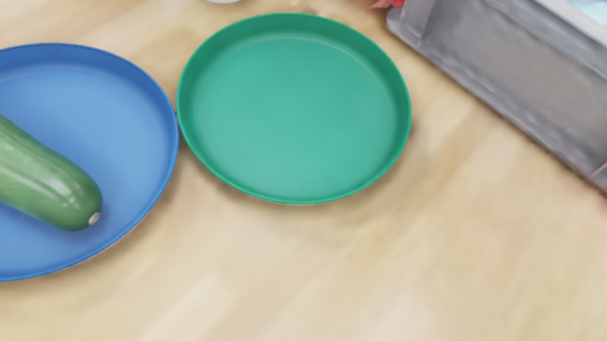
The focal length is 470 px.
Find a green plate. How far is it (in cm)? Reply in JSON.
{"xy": [313, 110], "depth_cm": 39.4}
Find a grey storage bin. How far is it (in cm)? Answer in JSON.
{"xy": [579, 113], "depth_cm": 38.1}
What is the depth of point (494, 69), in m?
0.41
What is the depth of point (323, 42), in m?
0.43
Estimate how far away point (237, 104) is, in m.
0.39
